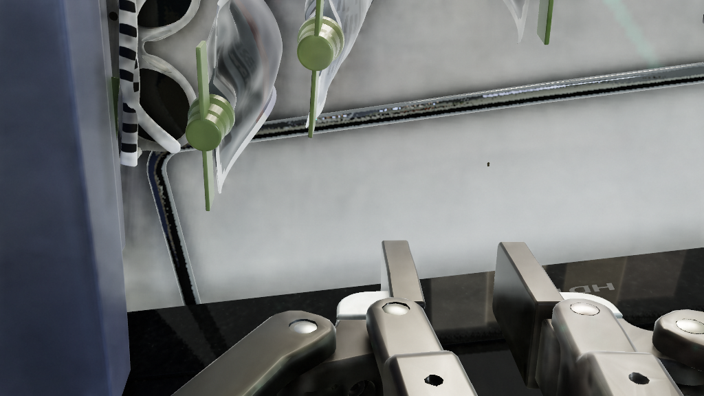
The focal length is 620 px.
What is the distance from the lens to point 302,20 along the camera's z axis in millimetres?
337

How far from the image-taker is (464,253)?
1.373 feet

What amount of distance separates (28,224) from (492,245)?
0.917ft

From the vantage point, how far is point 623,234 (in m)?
0.41

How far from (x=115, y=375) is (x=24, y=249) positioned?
9.1 cm

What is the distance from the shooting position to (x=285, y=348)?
0.364 feet

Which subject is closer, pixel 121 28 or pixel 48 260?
pixel 48 260

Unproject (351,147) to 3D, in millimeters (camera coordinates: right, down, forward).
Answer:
(0, -30, 377)

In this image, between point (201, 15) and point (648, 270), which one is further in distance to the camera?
point (648, 270)

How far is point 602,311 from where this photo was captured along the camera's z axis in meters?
0.12

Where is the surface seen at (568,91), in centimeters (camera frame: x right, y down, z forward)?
(12.1, -5.9, 34.7)

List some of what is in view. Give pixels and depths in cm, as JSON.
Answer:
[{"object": "snack pouch", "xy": [335, 20], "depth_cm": 23.4}]

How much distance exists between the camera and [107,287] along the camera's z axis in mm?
279

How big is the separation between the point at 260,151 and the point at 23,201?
0.519 ft

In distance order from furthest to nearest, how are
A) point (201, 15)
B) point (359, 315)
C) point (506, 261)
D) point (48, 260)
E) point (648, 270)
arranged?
point (648, 270) → point (201, 15) → point (48, 260) → point (506, 261) → point (359, 315)

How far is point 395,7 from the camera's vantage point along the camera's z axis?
0.33m

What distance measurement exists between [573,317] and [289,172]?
0.914 ft

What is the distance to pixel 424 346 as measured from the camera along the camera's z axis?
111mm
